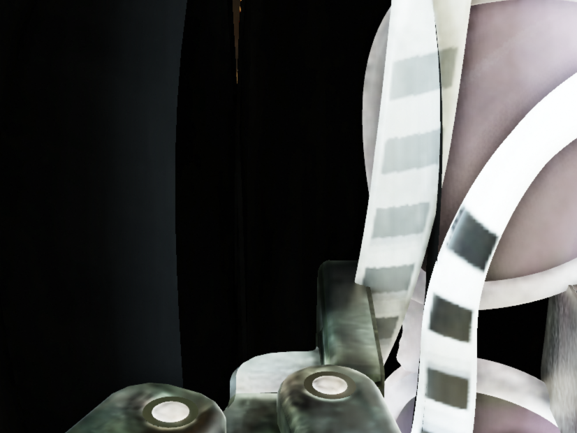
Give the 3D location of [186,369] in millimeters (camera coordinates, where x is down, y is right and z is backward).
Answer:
(24, -16, -170)

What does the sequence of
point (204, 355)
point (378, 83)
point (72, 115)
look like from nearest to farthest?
point (72, 115)
point (378, 83)
point (204, 355)

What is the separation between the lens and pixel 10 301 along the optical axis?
0.480 feet

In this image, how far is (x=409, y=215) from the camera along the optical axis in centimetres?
14.6

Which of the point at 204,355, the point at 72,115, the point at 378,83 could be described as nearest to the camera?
the point at 72,115

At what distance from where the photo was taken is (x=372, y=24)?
6.58 inches

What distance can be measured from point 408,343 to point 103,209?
6.0 cm

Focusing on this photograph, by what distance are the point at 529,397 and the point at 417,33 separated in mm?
65

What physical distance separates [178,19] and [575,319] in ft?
0.25

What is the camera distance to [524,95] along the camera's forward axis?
14.6 centimetres

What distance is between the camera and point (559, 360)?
0.531ft

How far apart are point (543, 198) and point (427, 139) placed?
0.03 m

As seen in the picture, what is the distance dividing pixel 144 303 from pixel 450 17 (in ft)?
0.17

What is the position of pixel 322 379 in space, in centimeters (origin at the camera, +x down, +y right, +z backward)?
(1.9, 0.4, -12.3)

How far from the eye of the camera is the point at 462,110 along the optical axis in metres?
0.15

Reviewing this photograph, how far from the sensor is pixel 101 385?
0.463 ft

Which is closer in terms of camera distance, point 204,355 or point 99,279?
point 99,279

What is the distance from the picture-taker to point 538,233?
0.16 meters

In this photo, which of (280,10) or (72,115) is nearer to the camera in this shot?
(72,115)

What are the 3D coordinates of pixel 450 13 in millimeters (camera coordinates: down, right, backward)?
(-24, 19, -129)

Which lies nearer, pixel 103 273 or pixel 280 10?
pixel 103 273

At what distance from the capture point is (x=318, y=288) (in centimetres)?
16.3

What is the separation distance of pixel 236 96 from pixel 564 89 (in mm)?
42
